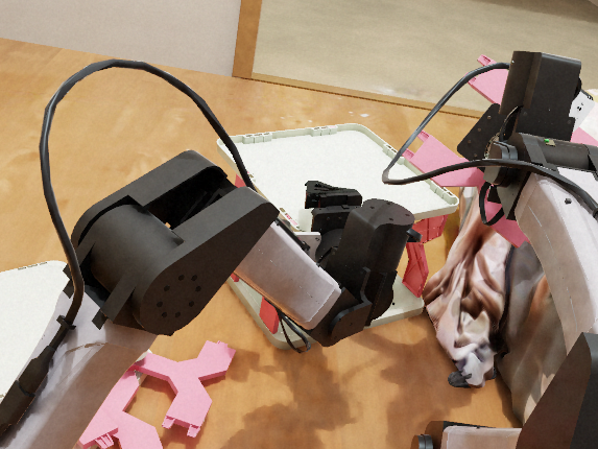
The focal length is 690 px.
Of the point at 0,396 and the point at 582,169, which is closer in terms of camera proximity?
the point at 582,169

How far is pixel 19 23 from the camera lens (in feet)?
5.644

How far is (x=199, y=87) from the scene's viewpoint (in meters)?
1.690

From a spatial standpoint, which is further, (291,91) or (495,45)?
(495,45)

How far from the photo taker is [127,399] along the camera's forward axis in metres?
0.792

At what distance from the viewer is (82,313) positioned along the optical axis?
0.471 meters

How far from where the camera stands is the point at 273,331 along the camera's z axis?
94.1 cm

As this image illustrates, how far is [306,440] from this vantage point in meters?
0.814

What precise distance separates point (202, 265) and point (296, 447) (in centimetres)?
41.1

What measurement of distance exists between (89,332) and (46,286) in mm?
506

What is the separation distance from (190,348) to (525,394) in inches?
17.17

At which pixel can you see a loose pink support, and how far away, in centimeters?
(183, 375), 83.4 centimeters

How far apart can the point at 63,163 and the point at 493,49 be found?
1.721m

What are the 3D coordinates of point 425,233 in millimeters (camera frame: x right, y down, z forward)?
(192, 14, 1043)

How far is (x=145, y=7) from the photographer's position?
5.566 feet

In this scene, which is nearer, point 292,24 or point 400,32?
point 292,24

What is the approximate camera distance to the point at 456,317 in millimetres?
989

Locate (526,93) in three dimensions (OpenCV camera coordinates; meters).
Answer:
(0.201, -0.116, 0.604)
